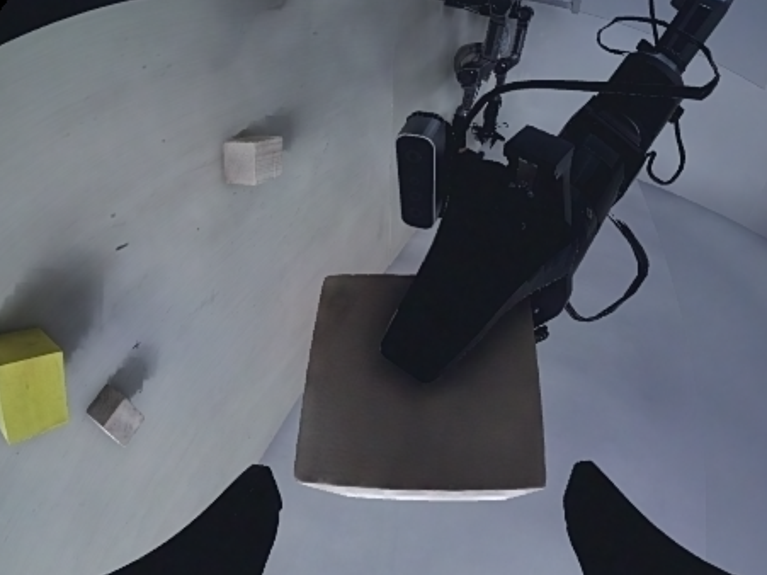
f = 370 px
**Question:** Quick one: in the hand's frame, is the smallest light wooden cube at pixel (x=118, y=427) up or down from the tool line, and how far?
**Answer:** Shift 0.094 m down.

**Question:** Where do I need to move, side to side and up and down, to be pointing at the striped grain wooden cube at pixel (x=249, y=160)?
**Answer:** Shift 0.192 m left and 0.118 m up.

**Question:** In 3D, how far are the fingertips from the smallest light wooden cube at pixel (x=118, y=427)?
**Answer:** 0.327 m.

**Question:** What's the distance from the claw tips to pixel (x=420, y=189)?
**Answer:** The gap is 0.164 m.

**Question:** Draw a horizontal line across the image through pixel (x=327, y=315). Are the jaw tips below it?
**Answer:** Yes.

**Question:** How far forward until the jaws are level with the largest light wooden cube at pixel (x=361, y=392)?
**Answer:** Approximately 0.020 m.

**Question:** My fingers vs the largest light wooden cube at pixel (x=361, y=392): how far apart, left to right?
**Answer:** Should be 0.020 m left.

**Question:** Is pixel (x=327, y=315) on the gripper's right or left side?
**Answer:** The answer is left.

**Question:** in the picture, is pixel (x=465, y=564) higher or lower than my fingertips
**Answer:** In the picture, pixel (x=465, y=564) appears lower than the fingertips.

